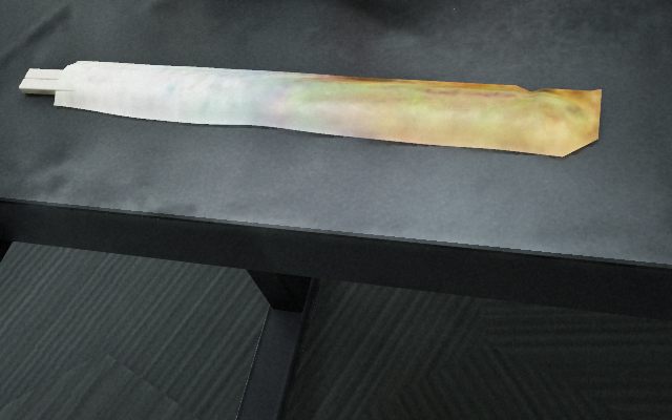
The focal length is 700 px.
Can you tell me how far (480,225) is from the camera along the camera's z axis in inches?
7.60

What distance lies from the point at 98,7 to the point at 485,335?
85.7 centimetres

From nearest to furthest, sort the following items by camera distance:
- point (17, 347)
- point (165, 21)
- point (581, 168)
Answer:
1. point (581, 168)
2. point (165, 21)
3. point (17, 347)

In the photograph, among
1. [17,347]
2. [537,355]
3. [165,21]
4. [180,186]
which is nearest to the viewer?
[180,186]

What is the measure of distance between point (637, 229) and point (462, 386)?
859mm

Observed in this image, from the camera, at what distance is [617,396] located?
947 millimetres

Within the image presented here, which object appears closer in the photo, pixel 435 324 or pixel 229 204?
pixel 229 204

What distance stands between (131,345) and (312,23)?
100.4cm

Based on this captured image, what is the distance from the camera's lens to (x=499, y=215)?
19.3 cm

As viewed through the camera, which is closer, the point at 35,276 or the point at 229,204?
the point at 229,204

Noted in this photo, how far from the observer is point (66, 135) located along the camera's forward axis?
0.803 ft

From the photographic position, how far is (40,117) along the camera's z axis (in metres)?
0.25

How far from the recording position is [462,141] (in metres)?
0.21

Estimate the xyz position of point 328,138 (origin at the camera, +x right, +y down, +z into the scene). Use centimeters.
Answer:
(-0.2, -2.2, 22.0)

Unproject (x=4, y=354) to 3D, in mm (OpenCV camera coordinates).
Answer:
(-563, 246, 1199)

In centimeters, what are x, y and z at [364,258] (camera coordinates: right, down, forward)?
(0.9, 1.5, 21.0)

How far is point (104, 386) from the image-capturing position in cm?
112.4

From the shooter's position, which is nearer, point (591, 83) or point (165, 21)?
point (591, 83)

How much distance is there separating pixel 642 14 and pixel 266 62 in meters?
0.12

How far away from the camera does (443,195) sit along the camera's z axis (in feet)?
0.66

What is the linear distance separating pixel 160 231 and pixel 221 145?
0.03 m

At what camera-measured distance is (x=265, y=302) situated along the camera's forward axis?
44.97 inches

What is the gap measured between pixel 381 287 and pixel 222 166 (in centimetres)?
90.5
